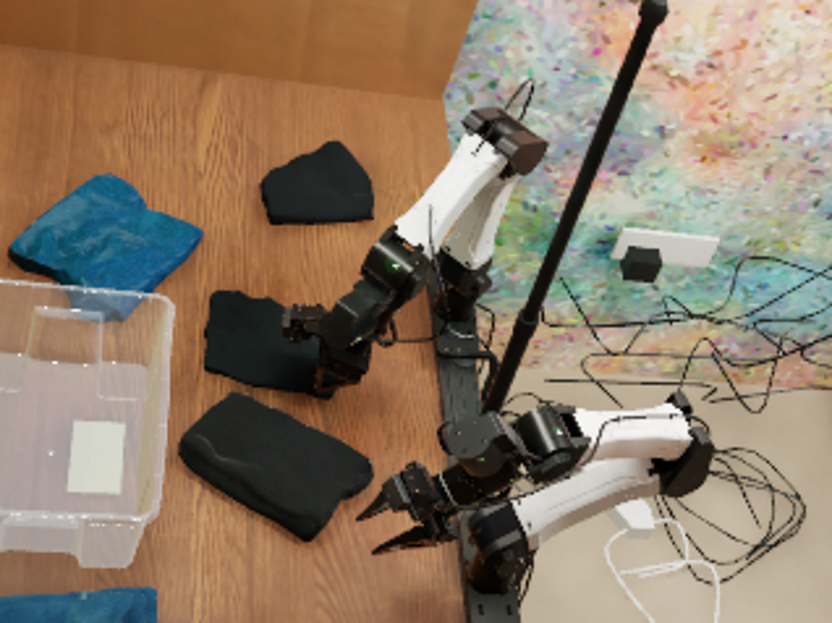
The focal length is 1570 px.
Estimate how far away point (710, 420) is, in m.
3.650
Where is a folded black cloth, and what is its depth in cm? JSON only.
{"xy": [312, 488], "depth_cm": 219.9}
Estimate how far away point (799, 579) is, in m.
3.399
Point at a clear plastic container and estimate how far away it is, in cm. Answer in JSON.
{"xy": [61, 370], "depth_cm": 224.0}
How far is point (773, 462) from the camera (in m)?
3.620
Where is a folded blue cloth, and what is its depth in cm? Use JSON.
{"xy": [64, 247], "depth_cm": 237.9}
